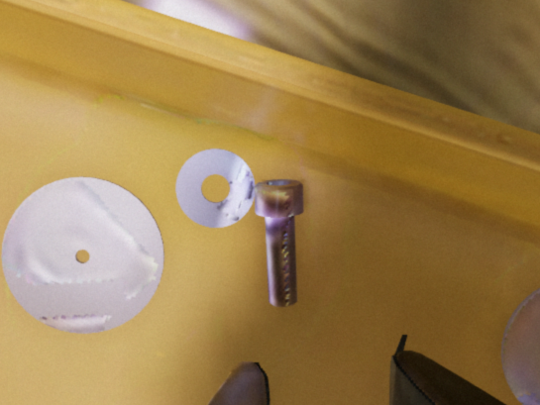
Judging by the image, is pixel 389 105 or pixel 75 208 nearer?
pixel 389 105

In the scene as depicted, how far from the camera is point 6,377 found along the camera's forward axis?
156 millimetres

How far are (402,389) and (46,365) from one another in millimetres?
91

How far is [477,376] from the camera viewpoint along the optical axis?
159 mm

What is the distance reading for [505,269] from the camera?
15.6cm

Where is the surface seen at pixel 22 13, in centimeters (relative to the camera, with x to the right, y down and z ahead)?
(-3.3, -2.5, 9.6)

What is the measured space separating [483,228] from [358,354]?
0.125 feet

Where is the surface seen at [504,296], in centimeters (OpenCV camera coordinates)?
(5.1, 2.0, 15.7)

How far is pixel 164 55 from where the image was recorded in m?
0.095

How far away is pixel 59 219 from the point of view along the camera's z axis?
0.493ft

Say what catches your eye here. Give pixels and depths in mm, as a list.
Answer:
- smallest silver washer (195, 206): 151 mm
- bolt (280, 254): 147 mm

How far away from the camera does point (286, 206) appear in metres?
0.144

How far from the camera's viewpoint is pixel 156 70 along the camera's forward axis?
109mm

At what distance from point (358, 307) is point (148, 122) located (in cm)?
6.0

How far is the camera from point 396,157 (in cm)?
12.3

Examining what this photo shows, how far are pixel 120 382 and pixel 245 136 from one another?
0.060 metres
